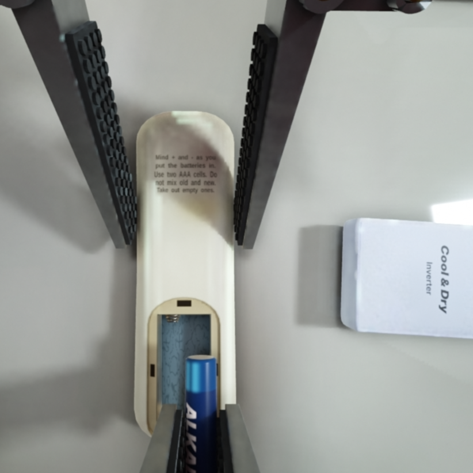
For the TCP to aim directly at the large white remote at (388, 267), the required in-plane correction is 0.079 m right and 0.051 m up.
